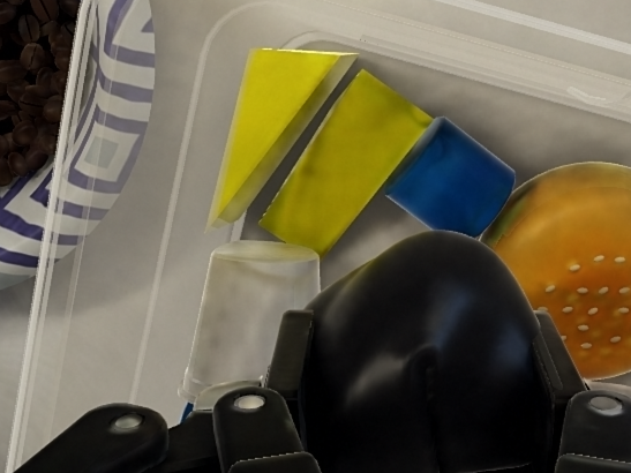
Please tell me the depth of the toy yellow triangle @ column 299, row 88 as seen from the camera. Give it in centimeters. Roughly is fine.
The camera is 24 cm from the toy yellow triangle @ column 299, row 88.
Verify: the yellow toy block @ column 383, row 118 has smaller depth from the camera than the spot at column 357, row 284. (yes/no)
no
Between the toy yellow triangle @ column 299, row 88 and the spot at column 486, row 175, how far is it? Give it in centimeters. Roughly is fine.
Straight line: 6 cm.
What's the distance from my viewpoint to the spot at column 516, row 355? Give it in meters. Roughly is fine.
About 0.16 m.
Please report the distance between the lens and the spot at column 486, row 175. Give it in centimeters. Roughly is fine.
It's roughly 25 cm from the lens.
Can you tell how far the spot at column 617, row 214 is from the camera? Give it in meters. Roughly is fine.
It's about 0.25 m away.
